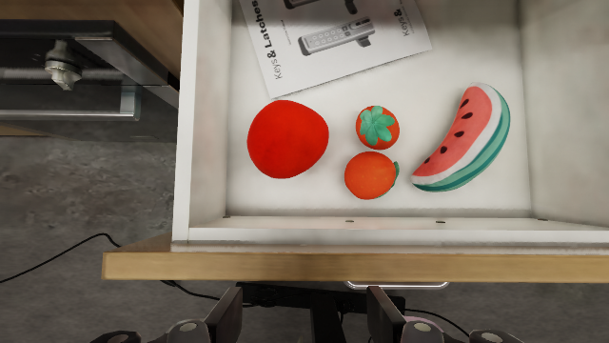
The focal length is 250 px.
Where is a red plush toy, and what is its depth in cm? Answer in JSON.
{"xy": [290, 151], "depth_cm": 21.3}
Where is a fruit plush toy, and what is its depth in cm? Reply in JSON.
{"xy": [378, 176], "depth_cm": 25.2}
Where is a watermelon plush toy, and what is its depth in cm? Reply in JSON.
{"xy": [454, 154], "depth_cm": 25.1}
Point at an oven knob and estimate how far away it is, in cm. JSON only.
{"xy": [67, 72], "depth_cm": 33.7}
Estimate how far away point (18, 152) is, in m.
1.022
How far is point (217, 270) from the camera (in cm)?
16.8
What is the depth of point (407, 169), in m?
0.298
